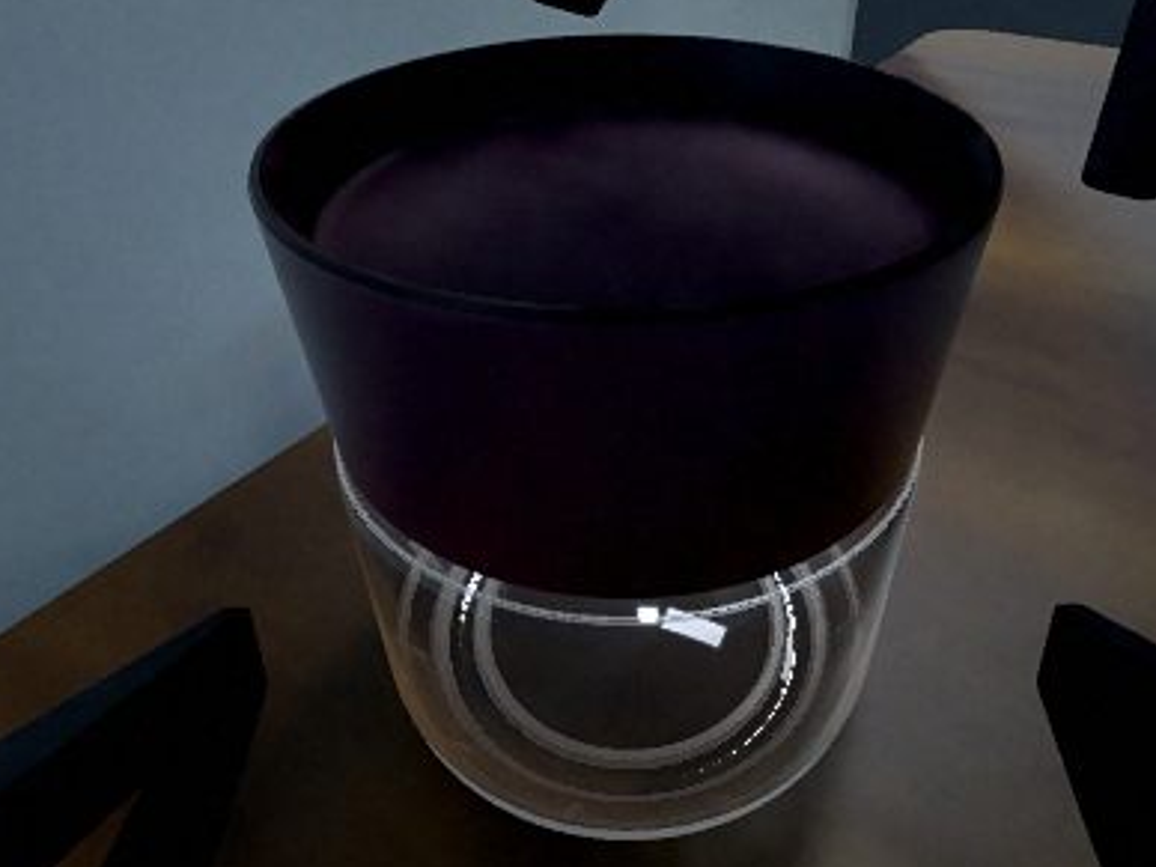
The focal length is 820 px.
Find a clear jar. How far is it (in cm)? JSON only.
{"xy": [576, 710], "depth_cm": 10.3}
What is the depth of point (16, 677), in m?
0.153
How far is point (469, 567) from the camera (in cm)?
9.5
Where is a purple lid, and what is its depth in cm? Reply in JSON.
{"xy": [549, 370], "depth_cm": 7.3}
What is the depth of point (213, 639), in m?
0.092
